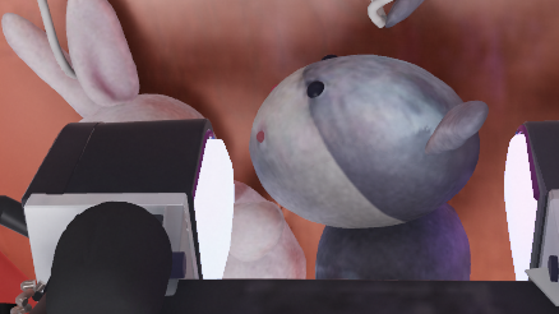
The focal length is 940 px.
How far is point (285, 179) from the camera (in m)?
0.176
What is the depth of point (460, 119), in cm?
15.1
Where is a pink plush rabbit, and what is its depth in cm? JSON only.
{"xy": [98, 81], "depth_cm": 21.4}
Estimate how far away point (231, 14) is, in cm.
21.6
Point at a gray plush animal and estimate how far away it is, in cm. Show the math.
Pixel: (310, 153)
Edges: (252, 164), (474, 170)
Apparent size = √((474 - 252)² + (170 - 164)²) = 222 px
Actual size ≈ 4.2 cm
Depth = focal length × actual size / apparent size = 940 × 4.2 / 222 = 17.8 cm
